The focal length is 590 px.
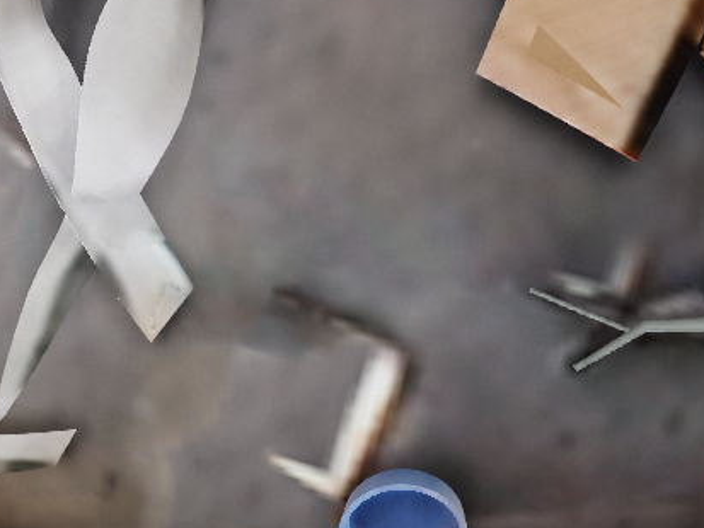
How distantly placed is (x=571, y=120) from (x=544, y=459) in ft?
0.273

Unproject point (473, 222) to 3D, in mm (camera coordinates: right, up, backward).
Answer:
(28, 10, -138)

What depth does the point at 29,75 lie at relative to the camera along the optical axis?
0.437 ft

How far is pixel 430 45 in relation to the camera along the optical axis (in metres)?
0.137

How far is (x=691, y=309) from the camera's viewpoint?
13.2 cm

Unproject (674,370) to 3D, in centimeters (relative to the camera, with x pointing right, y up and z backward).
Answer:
(8.1, -2.8, -13.4)

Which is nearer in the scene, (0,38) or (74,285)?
(0,38)

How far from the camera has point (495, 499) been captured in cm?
14.1

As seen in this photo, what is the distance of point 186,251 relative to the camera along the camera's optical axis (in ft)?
0.480

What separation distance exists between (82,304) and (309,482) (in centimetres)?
7.6

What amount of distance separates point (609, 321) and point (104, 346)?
12.9cm

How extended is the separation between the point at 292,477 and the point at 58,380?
0.232 feet

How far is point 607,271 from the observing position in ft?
0.442

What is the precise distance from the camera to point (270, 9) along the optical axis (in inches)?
5.56

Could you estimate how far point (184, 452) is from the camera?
0.149 metres

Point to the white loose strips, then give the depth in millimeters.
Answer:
(74, 125), 142 millimeters
